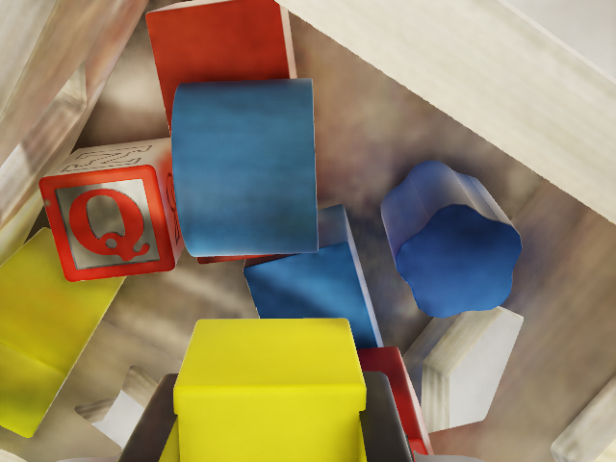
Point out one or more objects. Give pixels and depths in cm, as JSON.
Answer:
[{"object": "blue star block", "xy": [429, 213], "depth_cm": 16.4}, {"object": "letter cube", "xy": [136, 227], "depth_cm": 17.1}]

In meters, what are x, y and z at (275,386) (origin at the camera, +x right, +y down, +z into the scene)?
(-0.005, 0.024, 0.105)

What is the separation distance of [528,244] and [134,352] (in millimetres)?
122

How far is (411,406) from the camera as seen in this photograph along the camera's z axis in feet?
0.499

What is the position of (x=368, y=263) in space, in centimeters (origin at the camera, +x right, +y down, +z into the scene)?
(1.9, 1.0, 20.8)

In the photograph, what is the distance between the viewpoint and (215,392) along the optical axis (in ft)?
0.341

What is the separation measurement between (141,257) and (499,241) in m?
0.091

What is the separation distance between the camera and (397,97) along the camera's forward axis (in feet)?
0.620

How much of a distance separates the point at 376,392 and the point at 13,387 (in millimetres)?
85

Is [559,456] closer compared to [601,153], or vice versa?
[601,153]

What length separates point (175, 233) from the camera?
180mm

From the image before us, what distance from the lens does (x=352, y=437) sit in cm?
10.7

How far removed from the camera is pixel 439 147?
19.4 cm

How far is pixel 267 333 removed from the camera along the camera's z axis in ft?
0.410

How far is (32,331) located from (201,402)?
0.069 m

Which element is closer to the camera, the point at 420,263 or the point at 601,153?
the point at 601,153

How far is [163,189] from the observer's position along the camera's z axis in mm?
172

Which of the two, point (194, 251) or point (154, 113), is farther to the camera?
point (154, 113)
